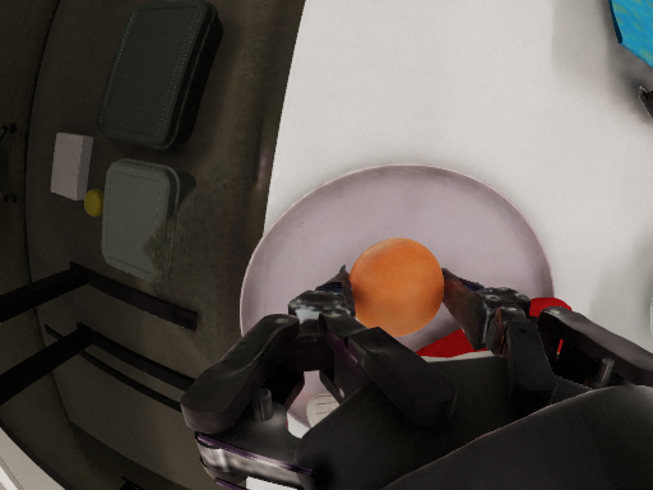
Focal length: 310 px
Operator: How do pixel (296, 308) and pixel (421, 73) compare, which is closer to the camera?
(1) pixel (421, 73) (2) pixel (296, 308)
Robot: (2)
Operator: How do pixel (462, 322) and pixel (396, 397) compare, which is closer to the camera?
(1) pixel (462, 322) (2) pixel (396, 397)
Robot: (2)
Operator: How do pixel (355, 361) and pixel (68, 194) compare, which is closer to the camera?
(1) pixel (68, 194) (2) pixel (355, 361)
Robot: (2)
Operator: distance from camera to pixel (531, 32)?
(1) 0.111 m (2) 0.183 m (3) 0.041 m (4) 0.068 m
Robot: (2)
Operator: What's the as-the-crow-flies distance from pixel (355, 361) to pixel (462, 322)?
(1) 0.020 m (2) 0.170 m (3) 0.083 m (4) 0.040 m
Robot: (3)
Operator: what is distance between pixel (421, 73) and pixel (531, 32)
(1) 0.117 m (2) 0.209 m
Robot: (1)
